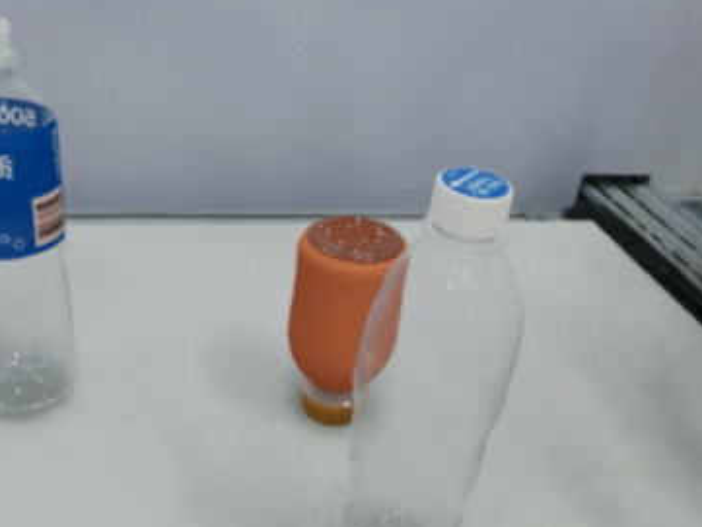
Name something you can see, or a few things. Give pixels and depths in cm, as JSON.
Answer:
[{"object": "orange brown bottle cap", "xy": [321, 415], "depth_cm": 48.9}, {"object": "clear bottle", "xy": [434, 421], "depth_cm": 31.7}]

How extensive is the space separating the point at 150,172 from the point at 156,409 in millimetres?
324

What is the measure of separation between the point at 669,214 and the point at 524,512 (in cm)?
48.2

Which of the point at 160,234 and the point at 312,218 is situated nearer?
the point at 160,234

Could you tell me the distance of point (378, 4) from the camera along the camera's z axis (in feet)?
2.389

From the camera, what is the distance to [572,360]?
584 mm

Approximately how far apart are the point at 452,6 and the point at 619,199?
0.278m

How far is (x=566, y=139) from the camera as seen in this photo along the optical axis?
0.847 meters

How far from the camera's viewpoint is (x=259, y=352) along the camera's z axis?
549 millimetres

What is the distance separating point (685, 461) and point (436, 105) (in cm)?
42.3

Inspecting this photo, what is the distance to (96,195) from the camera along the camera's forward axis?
0.756 m

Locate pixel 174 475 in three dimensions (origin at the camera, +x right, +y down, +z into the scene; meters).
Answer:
(-0.096, 0.115, 0.446)

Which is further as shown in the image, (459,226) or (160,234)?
(160,234)

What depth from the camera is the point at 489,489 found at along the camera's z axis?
46.3 cm

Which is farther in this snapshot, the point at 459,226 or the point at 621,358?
the point at 621,358

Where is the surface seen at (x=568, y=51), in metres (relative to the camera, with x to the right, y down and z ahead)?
(0.217, -0.212, 0.796)

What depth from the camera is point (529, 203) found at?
0.877 metres

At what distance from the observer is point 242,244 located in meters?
0.675
